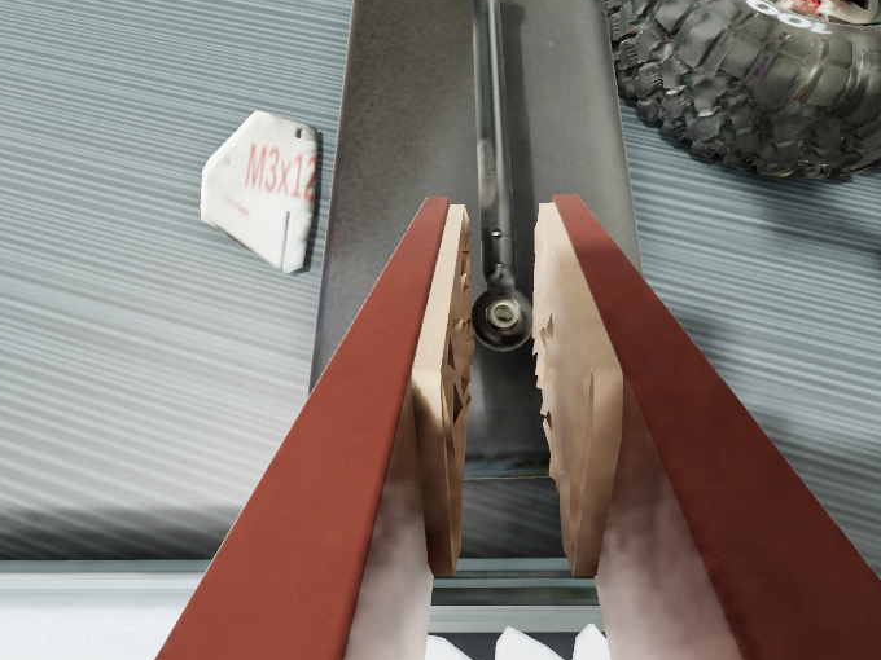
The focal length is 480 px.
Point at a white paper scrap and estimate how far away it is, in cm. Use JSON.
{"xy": [272, 163], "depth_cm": 13.4}
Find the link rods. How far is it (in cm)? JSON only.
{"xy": [496, 237], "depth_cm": 7.6}
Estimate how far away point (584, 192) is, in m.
0.109
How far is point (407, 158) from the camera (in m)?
0.114
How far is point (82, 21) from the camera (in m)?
0.160
